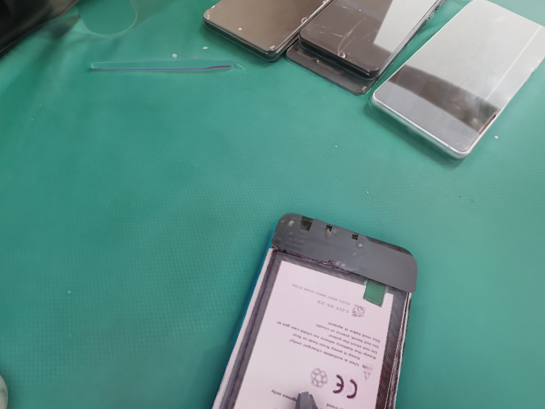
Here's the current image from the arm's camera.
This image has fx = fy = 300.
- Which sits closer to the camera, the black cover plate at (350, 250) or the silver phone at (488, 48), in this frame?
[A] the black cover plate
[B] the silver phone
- A
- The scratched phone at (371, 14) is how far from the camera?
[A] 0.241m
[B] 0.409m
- A
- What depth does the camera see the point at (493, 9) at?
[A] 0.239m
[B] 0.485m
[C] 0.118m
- A
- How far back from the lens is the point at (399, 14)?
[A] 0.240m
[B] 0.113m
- A
